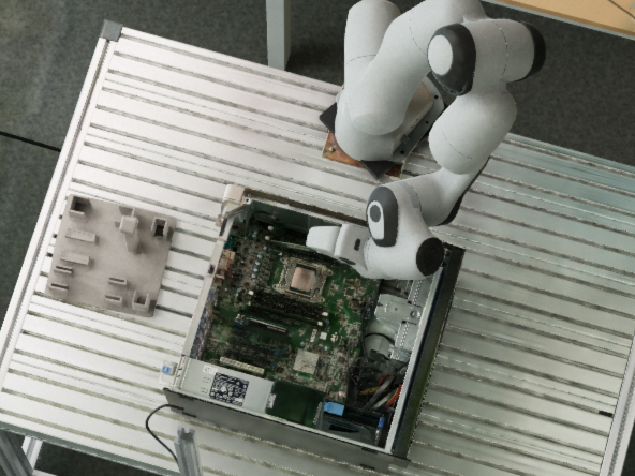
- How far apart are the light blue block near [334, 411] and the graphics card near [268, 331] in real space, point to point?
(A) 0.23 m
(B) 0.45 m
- A
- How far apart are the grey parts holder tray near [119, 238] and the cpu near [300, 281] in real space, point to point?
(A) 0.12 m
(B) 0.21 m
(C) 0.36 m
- C
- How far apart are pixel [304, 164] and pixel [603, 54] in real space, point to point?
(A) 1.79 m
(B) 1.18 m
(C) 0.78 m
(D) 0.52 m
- B
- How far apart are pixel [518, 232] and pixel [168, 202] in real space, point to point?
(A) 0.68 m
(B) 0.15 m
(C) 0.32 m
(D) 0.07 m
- A
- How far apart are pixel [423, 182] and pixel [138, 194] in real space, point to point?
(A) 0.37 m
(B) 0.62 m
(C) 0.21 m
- B
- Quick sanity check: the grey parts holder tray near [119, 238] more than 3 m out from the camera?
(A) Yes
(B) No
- A
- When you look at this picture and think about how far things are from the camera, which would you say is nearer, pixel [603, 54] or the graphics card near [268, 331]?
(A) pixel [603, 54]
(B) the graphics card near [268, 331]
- B
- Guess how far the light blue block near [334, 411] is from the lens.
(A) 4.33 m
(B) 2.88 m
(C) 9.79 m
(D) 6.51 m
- A
